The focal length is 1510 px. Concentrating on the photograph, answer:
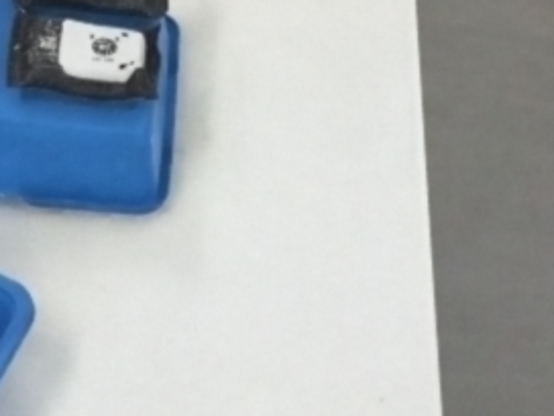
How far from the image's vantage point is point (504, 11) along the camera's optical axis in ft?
8.387

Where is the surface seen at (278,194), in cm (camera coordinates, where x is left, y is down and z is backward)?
(-0.1, -1.1, -130.4)

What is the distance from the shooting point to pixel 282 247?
127.0 cm

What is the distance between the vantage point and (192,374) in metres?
1.185

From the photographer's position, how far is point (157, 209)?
127.1 centimetres

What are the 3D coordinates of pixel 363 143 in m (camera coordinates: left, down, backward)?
(-0.076, -0.057, -1.350)

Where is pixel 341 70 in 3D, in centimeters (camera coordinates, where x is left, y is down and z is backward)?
(-5.9, -12.7, -140.1)

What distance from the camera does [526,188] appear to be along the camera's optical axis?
91.56 inches

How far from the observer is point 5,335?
1.093 metres

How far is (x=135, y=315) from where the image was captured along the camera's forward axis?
3.977 feet

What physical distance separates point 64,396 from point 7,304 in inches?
3.51

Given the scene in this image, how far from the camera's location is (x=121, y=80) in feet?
3.989

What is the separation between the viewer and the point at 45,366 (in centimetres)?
117.4
